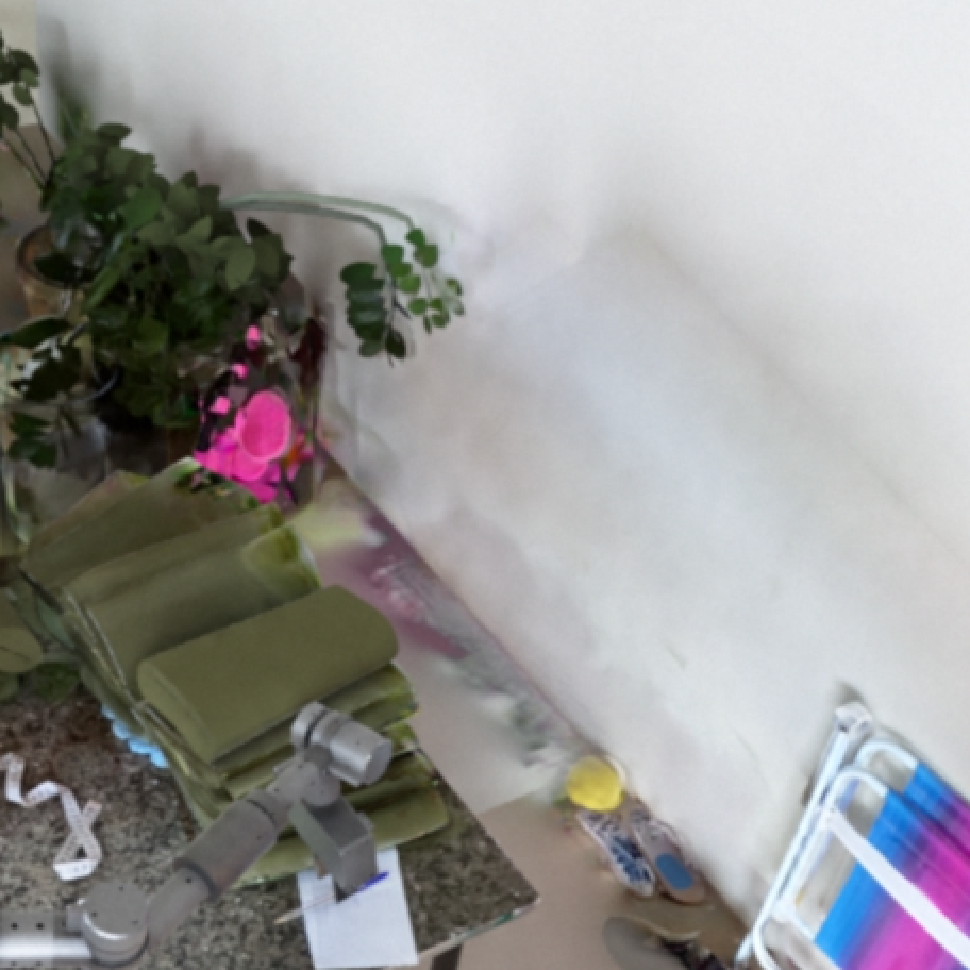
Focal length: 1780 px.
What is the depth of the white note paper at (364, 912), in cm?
220.3
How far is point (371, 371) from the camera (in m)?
3.699
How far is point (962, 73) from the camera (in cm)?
219.3
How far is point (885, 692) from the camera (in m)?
2.674
